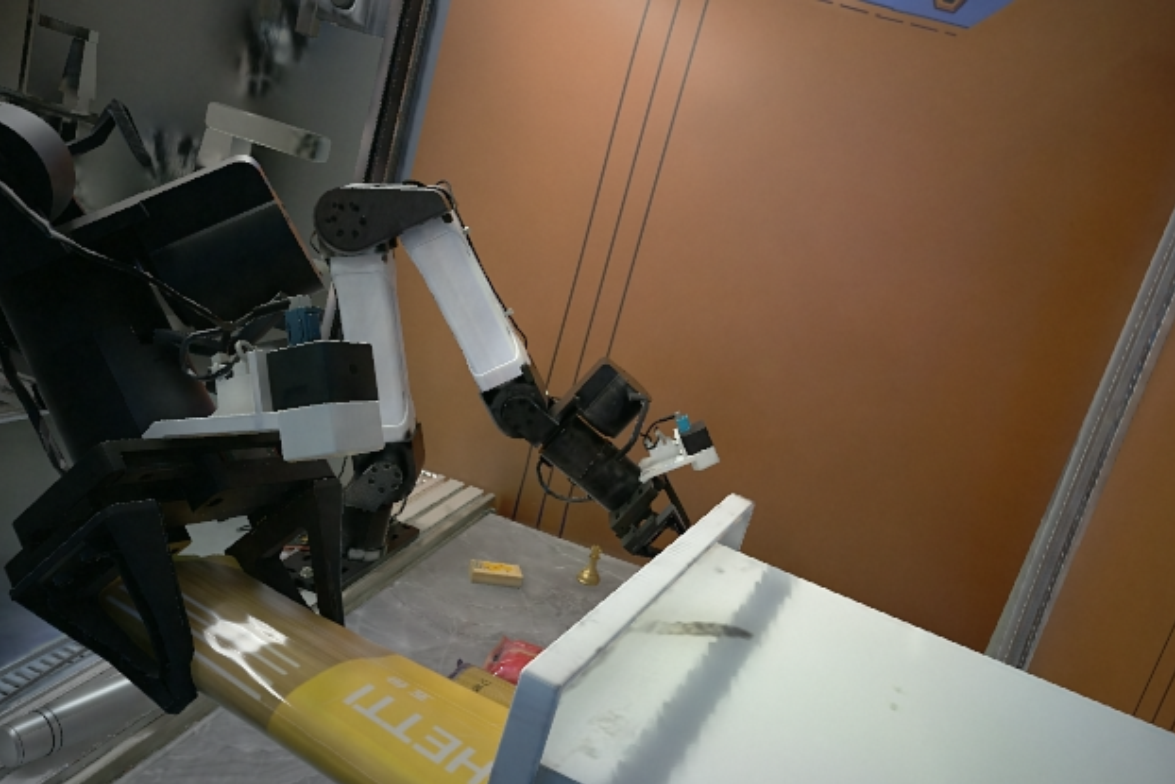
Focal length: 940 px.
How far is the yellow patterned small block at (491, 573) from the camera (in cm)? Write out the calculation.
Physical size ≈ 6.1 cm
Opposite edges: (468, 571), (523, 577)
Size in pixels = √((523 − 468)² + (577 − 571)²) = 55 px
Distance = focal length × physical size ÷ size in pixels = 940 × 6.1 ÷ 55 = 104.3 cm
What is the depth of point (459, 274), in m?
0.942
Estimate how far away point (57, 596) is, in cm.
35.9
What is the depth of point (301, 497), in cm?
43.7
